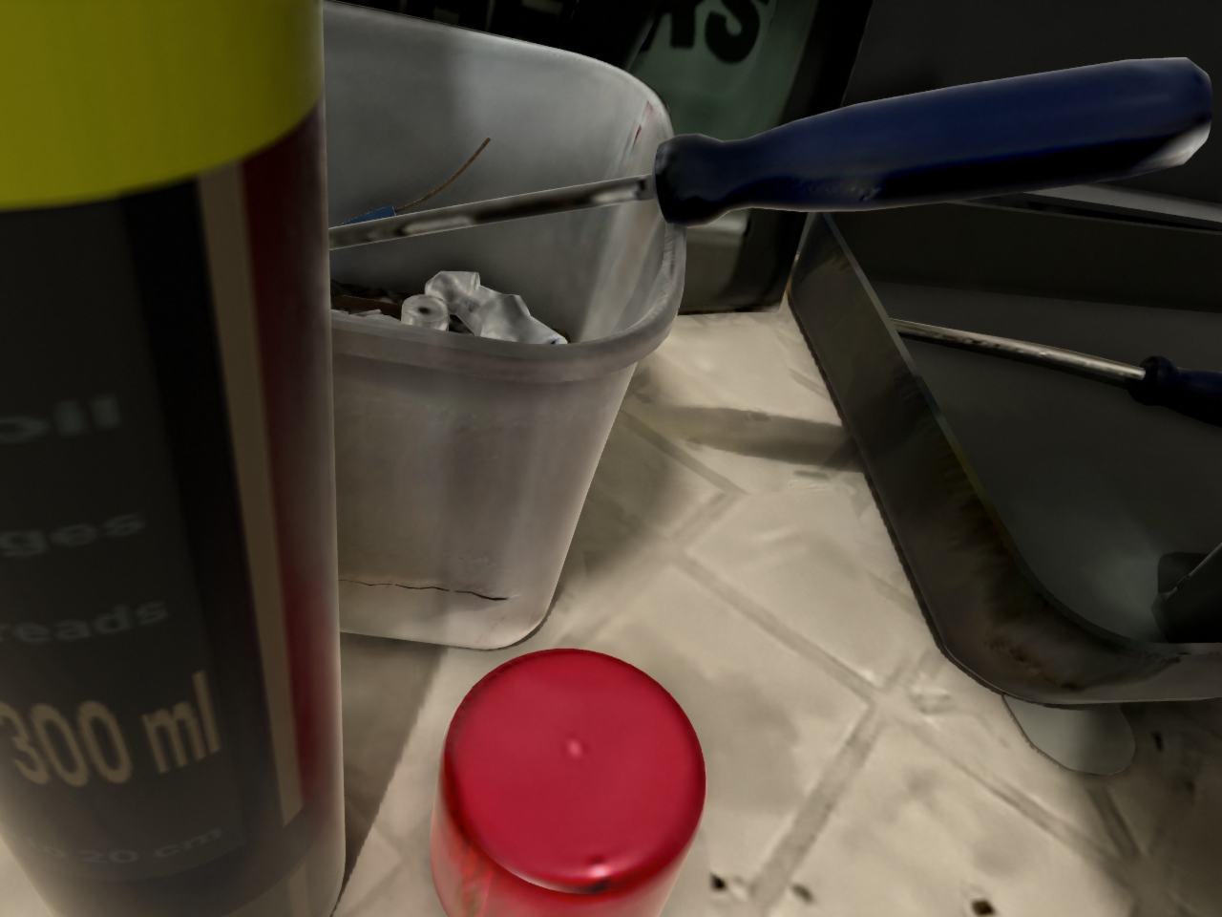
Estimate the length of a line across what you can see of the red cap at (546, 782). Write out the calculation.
Physical size ≈ 5.4 cm
Edge pixels: (436, 782), (707, 782)
Size in pixels = 707 − 436 = 271 px
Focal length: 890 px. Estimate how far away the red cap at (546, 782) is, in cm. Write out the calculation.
Distance from the camera = focal length × physical size / size in pixels = 890 × 5.4 / 271 = 17.7 cm
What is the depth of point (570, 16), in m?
0.272
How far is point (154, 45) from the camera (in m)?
0.057
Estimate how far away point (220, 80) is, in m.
0.063
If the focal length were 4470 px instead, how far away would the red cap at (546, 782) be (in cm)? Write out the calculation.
Distance from the camera = focal length × physical size / size in pixels = 4470 × 5.4 / 271 = 89.1 cm
